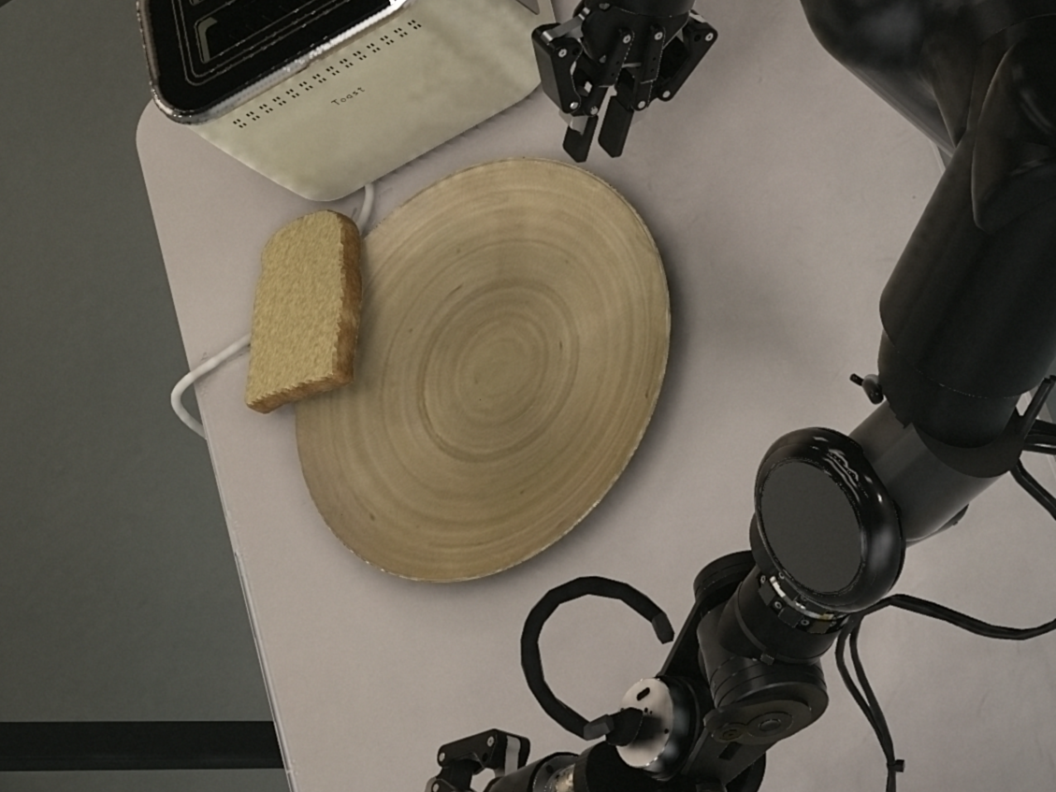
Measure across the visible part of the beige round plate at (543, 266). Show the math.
True span ≈ 30.3 cm
Edges: (404, 577), (574, 164)
Span in pixels = √((574 − 404)² + (577 − 164)²) = 447 px
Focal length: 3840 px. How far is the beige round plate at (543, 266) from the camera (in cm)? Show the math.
Depth = focal length × true span / span in pixels = 3840 × 30.3 / 447 = 260.3 cm
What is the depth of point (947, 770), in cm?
231.9
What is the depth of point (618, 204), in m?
2.575
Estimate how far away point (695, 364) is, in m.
2.526
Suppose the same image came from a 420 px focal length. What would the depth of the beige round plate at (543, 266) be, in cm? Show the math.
Depth = focal length × true span / span in pixels = 420 × 30.3 / 447 = 28.5 cm
